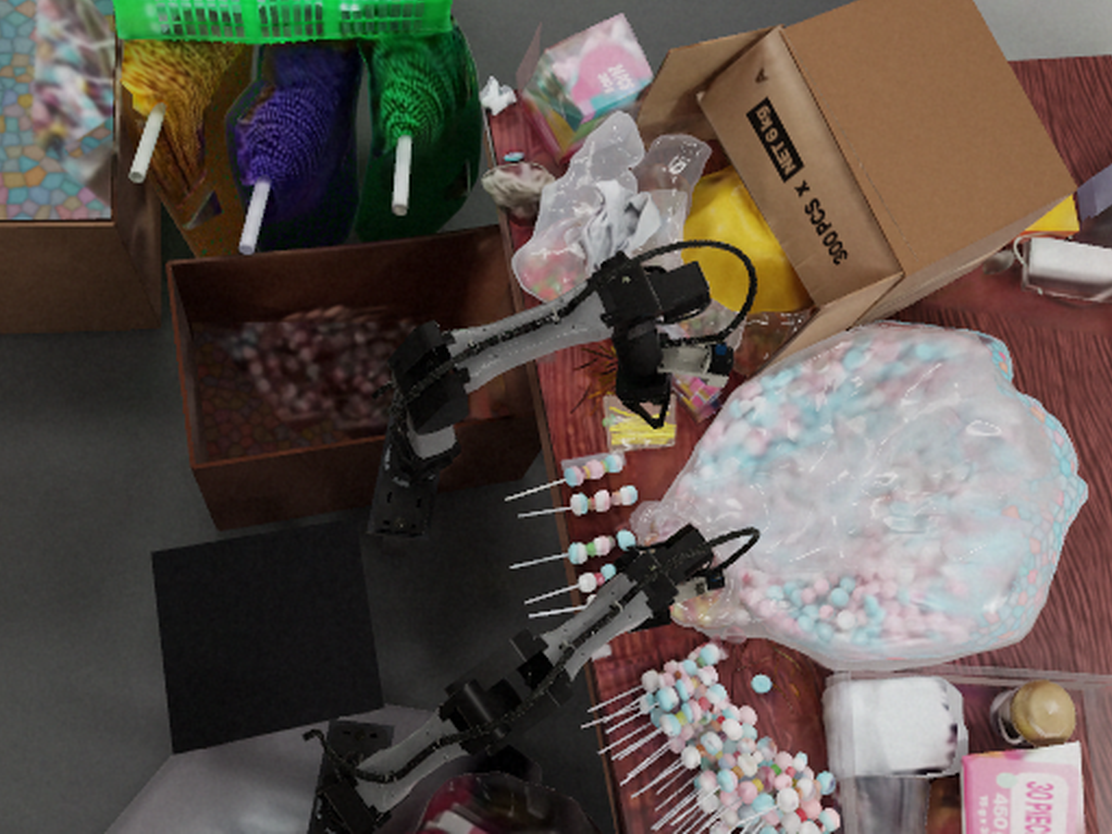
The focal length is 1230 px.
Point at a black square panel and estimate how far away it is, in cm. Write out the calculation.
Position in the image: (301, 612)
Endpoints: (247, 535), (280, 731)
Size in the image = √((280 - 247)² + (731 - 535)²) = 199 px
Actual size ≈ 30.0 cm
Distance from the camera = focal length × actual size / size in the image = 1230 × 30.0 / 199 = 185.4 cm
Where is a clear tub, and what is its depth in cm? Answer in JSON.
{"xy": [1110, 804], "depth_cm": 186.5}
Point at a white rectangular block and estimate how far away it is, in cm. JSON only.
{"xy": [1086, 271], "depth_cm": 216.8}
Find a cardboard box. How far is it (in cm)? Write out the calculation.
Position in the image: (856, 125)
Endpoints: (787, 27), (914, 302)
Size in the image = √((914 - 787)² + (302 - 27)²) = 303 px
Actual size ≈ 46.6 cm
Distance from the camera = focal length × actual size / size in the image = 1230 × 46.6 / 303 = 189.2 cm
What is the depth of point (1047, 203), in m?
1.809
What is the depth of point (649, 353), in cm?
149.9
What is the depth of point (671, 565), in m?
1.458
